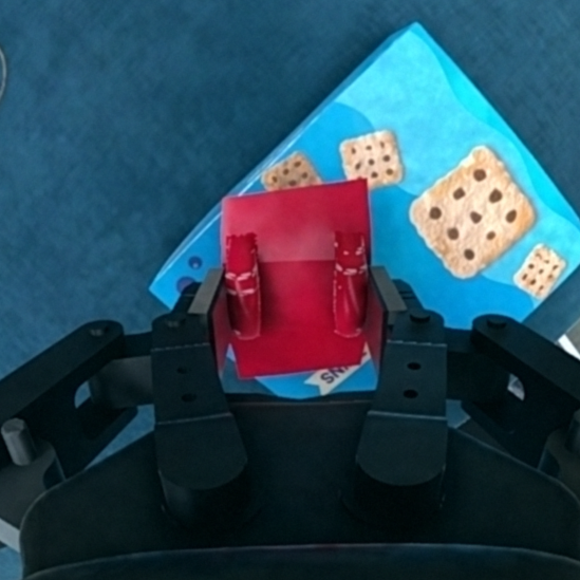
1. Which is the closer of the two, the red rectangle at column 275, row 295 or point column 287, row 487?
Point column 287, row 487.
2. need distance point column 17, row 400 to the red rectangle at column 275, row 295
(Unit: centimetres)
About 9.3 cm.
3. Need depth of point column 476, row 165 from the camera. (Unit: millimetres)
About 184 mm.
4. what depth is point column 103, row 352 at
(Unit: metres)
About 0.103 m.
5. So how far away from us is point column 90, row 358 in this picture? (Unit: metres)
About 0.099 m.
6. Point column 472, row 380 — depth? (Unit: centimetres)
About 11.1 cm.
